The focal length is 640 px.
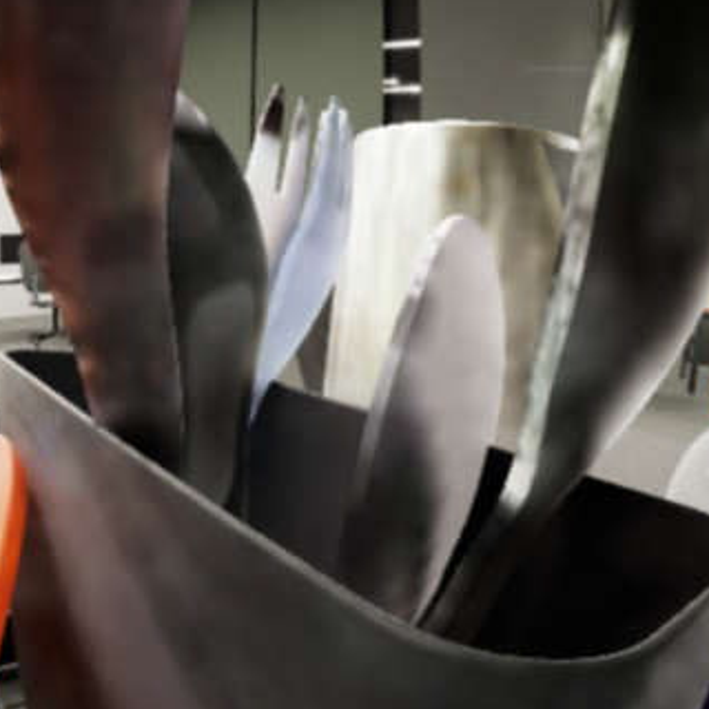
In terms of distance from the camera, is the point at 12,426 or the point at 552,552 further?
the point at 12,426

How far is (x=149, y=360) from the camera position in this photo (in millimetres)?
72

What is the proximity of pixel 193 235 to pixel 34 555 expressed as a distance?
0.072 m

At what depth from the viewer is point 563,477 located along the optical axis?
7.4 cm

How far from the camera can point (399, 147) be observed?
26.5 cm

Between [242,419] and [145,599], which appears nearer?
[145,599]

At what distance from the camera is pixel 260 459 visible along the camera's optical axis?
0.143 metres

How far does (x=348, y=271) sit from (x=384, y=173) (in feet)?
0.158

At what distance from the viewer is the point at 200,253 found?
8.2 cm

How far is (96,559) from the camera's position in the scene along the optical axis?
7.7 centimetres

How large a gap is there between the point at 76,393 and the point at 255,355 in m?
0.082

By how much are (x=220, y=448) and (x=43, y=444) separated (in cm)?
3.1

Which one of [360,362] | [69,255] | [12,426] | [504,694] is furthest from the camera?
[360,362]

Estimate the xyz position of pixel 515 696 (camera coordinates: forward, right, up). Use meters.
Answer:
(0.033, 0.010, -0.020)

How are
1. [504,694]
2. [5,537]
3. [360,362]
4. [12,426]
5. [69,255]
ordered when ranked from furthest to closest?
[360,362]
[12,426]
[5,537]
[69,255]
[504,694]

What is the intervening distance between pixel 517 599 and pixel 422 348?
4.1 cm

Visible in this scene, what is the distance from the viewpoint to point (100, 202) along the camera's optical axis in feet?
0.198

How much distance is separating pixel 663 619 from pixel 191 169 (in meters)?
0.087

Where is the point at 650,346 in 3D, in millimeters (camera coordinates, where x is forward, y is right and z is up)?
(66, 33, 1)

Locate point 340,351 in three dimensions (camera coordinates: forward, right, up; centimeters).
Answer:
(29.8, -0.7, 0.2)

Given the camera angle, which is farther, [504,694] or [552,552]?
[552,552]

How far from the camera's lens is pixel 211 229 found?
85mm

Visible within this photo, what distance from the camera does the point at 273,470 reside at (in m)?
0.138
